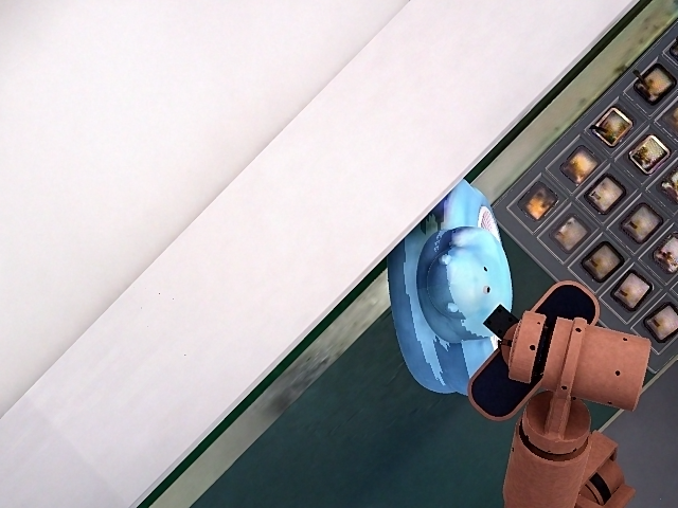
Input: Any idea how far the spot at (185, 211) is from the dark-rimmed case located at (647, 151)? Reply in plain English.
Output: About 666 millimeters.
Input: Any idea how far the spot at (79, 329) is from the spot at (135, 196)? Reply in plain English.
Output: About 139 millimeters.
Input: Any idea how far the spot at (20, 314) is from the spot at (430, 239)? Reply in plain English.
Output: About 445 millimeters.
Input: Any idea how far the spot at (304, 487) is from the spot at (299, 455)? Reply in plain English.
Output: About 42 millimeters.
Input: What's the range from the camera to the spot at (20, 314)? Reply in plain English.
Output: About 1120 millimeters from the camera.
Input: Is the spot at (79, 329) farther from the camera than the spot at (304, 487), or is it the other way around? Reply in plain English.
Output: That's the spot at (304, 487).
Input: the depth at the dark-rimmed case located at (647, 151)? Reply in plain English.
Output: Close to 1480 millimeters.
